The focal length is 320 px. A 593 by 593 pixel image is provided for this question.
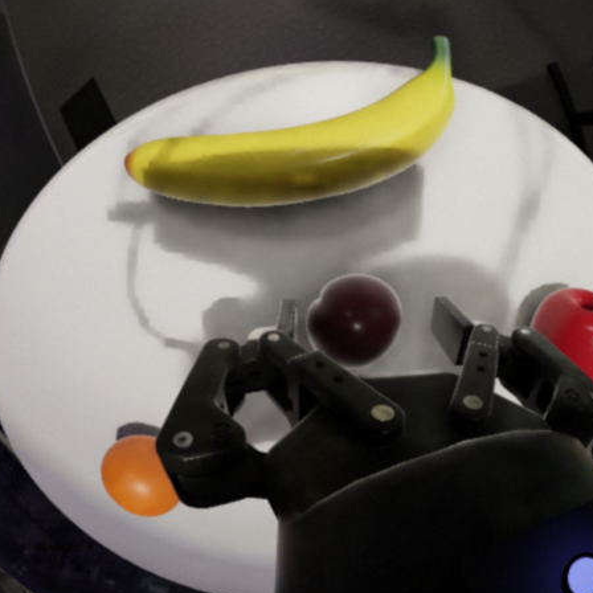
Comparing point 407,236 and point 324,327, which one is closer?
point 324,327

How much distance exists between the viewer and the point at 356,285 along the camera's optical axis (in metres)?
0.148

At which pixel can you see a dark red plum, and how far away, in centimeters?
(348, 320), 13.9 centimeters

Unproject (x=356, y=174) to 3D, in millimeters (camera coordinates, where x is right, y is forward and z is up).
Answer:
(26, 128, 53)

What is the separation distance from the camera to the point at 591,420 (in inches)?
2.52

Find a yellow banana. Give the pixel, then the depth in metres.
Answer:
(275, 179), 0.127 metres

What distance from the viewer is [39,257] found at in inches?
6.98

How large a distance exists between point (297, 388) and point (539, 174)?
20.0 centimetres

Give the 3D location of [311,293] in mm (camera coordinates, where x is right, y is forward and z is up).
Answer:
(9, 186, 2)

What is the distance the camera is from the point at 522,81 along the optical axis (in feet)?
3.035

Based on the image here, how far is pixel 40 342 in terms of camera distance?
20.6cm

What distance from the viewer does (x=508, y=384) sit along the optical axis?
0.373 feet

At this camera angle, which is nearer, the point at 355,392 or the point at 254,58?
the point at 355,392

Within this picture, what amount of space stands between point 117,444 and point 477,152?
1.053 ft

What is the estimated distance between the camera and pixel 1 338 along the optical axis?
0.679 ft

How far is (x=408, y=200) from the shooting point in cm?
16.4

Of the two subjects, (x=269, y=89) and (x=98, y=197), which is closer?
(x=269, y=89)

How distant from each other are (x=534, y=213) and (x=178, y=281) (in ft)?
0.772

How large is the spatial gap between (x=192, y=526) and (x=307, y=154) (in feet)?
1.354
